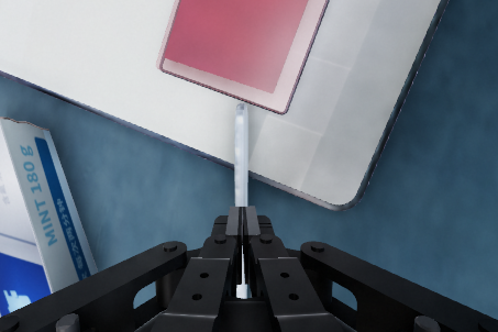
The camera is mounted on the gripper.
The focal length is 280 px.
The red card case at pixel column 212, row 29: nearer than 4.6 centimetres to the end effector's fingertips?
No.

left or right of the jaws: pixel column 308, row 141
Right.

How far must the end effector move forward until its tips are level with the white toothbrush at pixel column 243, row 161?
Approximately 1.9 centimetres.

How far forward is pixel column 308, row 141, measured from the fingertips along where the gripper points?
Approximately 2.6 centimetres.

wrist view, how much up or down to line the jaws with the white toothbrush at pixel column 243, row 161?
Up by 3.2 centimetres.

